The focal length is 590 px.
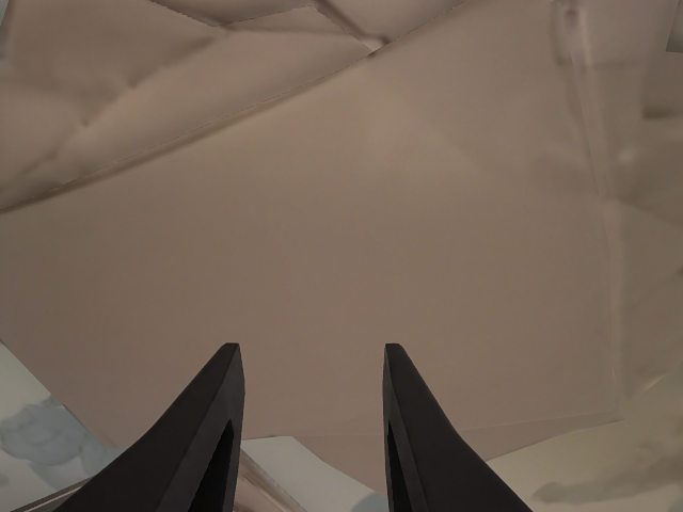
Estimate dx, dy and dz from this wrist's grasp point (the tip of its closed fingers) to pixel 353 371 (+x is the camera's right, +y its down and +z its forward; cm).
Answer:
(1.0, 1.7, 7.9)

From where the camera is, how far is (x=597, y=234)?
16.7 centimetres

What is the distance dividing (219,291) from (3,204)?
66 millimetres

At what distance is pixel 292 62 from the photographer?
0.143 m

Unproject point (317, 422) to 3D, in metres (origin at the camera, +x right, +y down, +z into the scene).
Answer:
(-0.009, 0.062, 0.220)

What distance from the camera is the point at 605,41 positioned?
0.142 m

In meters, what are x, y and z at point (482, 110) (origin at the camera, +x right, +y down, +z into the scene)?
(0.035, -0.036, 0.146)

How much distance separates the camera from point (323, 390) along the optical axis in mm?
209

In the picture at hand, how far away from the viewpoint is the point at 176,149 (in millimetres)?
154

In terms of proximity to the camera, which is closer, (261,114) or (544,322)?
(261,114)

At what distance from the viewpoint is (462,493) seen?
0.244ft

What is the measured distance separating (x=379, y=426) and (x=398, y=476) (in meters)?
0.114

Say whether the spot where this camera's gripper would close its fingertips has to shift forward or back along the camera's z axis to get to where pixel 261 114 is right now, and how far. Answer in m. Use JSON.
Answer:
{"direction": "forward", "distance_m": 0.024}

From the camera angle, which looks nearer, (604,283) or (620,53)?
(620,53)

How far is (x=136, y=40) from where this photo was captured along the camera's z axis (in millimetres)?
141

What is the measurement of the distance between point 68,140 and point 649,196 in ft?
0.526

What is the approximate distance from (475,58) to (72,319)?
0.476 feet

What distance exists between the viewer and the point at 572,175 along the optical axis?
0.512 ft

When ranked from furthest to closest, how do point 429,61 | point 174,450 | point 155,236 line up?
point 155,236 → point 429,61 → point 174,450

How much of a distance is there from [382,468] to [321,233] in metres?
0.120

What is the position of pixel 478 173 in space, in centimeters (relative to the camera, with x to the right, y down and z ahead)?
(3.6, -2.2, 15.6)

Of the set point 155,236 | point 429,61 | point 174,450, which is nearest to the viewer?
point 174,450

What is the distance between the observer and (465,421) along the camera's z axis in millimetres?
217

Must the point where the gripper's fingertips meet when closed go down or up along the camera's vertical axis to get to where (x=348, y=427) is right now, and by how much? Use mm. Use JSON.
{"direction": "down", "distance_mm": 41}

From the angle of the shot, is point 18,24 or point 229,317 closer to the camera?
point 18,24

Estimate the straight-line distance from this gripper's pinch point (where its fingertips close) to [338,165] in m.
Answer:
0.056

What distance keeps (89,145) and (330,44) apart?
0.070 meters
